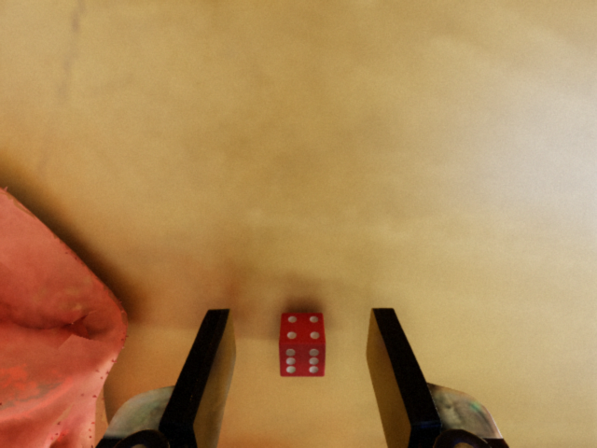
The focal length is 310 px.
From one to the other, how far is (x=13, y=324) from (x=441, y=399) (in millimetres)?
116

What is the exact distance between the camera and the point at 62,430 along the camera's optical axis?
99mm

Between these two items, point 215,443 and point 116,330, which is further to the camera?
point 116,330

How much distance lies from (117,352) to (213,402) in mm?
46

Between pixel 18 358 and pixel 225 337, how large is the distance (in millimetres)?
56

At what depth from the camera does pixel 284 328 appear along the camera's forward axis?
0.101 m

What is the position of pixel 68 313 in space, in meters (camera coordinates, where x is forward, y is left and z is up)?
(0.091, 0.068, -0.026)

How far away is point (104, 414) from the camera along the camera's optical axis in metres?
0.125

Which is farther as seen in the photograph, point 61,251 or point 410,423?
point 61,251

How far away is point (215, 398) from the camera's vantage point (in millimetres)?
76

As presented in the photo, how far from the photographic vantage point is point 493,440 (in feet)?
0.202

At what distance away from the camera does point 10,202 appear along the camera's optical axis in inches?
3.37

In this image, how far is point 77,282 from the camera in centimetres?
9.4

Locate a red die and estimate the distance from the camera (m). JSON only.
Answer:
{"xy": [298, 347], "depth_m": 0.095}

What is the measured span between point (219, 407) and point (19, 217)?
0.249 ft

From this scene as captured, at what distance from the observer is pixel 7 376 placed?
0.273 ft

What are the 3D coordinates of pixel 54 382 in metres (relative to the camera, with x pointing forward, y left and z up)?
(0.089, 0.070, -0.045)
